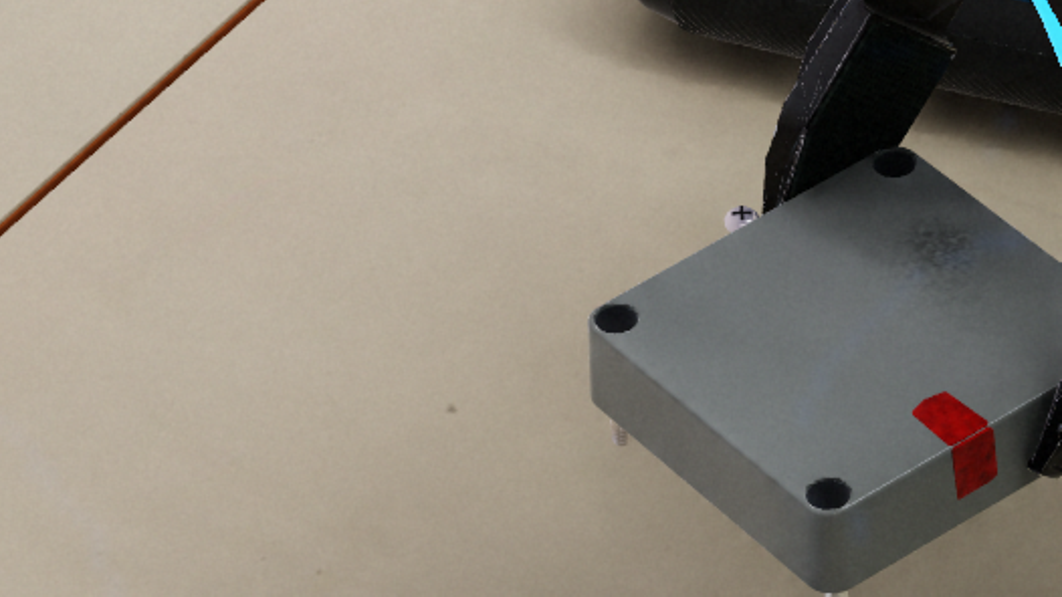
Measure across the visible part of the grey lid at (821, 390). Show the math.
Actual size ~ 8.3 cm
Endpoints: (677, 475), (1051, 256)
Size in pixels = sqrt((1051 - 677)**2 + (475 - 256)**2) = 433 px
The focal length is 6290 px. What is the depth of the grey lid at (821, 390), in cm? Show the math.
Depth = focal length * actual size / size in pixels = 6290 * 8.3 / 433 = 120.6 cm
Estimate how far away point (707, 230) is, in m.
1.348
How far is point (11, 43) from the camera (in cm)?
142.1
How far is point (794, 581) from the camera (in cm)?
126.4
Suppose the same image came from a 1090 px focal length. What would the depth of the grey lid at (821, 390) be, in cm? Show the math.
Depth = focal length * actual size / size in pixels = 1090 * 8.3 / 433 = 20.9 cm
